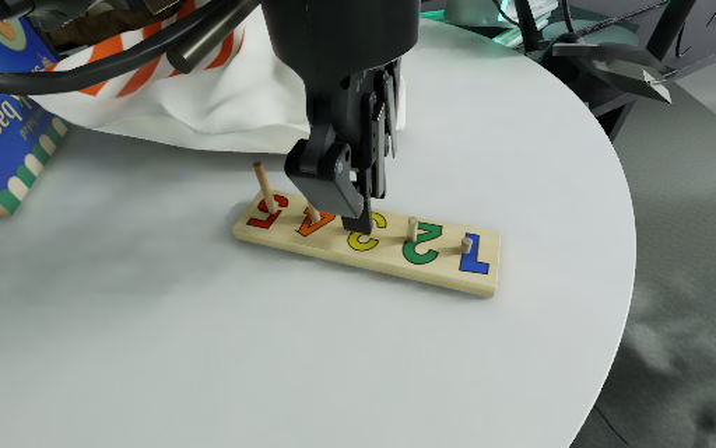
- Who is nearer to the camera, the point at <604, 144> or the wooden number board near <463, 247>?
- the wooden number board near <463, 247>
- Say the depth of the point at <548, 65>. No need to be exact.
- 23 inches
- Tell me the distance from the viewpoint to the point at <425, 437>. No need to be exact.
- 8 inches
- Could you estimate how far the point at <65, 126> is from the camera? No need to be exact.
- 18 inches
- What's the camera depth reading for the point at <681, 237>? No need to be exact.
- 62 inches
